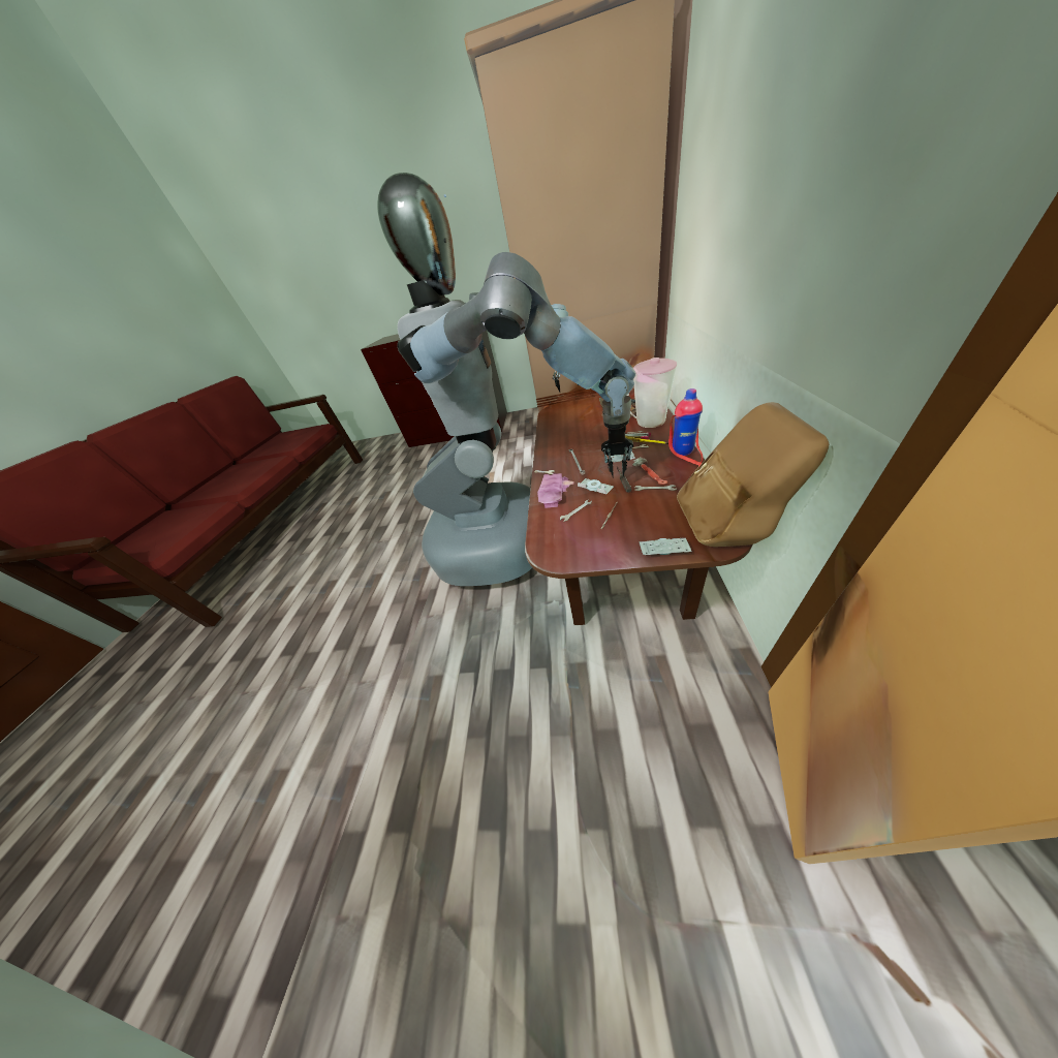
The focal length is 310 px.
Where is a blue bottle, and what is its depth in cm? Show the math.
Location: (685, 445)
Endpoints: (686, 417), (686, 460)
Apparent span = 460 − 417 = 43 px
True span ≈ 14.7 cm
Depth = focal length × true span ÷ apparent span = 310 × 14.7 ÷ 43 = 106.0 cm
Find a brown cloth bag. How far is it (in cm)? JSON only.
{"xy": [781, 457], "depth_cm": 64.9}
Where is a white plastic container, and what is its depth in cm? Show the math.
Location: (656, 402)
Endpoints: (644, 426), (654, 375)
Apparent span = √((654 − 644)² + (426 − 375)²) = 52 px
True span ≈ 20.7 cm
Depth = focal length × true span ÷ apparent span = 310 × 20.7 ÷ 52 = 123.4 cm
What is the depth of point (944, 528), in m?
0.405
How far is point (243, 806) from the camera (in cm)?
100.1
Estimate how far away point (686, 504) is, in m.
0.868
